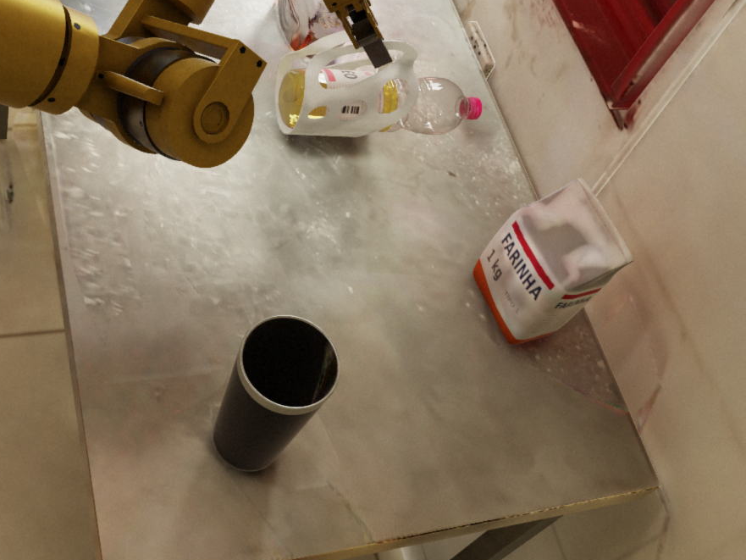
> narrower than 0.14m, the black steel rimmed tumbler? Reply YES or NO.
YES
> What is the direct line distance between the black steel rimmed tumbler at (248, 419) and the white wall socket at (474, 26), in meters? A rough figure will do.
0.75
